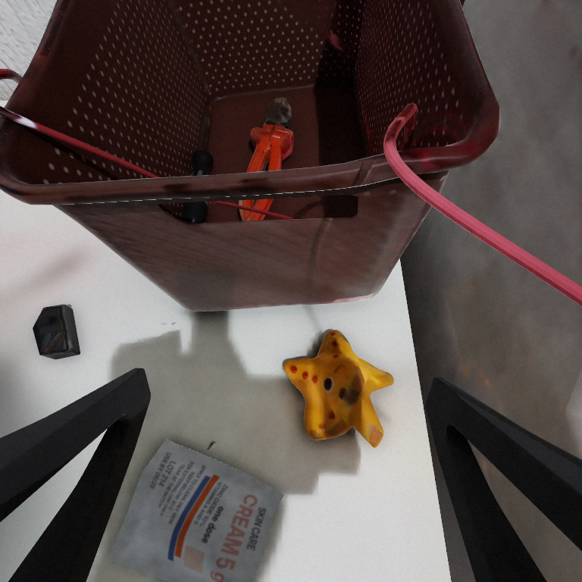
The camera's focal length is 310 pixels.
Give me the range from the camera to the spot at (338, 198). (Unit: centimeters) roughly 26.9 centimetres
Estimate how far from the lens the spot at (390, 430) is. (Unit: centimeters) roughly 20.4 centimetres
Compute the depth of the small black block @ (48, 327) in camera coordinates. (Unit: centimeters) roughly 22.1 centimetres
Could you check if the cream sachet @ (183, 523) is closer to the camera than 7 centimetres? no
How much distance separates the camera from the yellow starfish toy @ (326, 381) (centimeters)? roughly 19.2 centimetres
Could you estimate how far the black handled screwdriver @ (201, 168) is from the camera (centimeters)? roughly 27.6 centimetres
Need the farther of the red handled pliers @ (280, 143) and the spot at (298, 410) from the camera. the red handled pliers @ (280, 143)
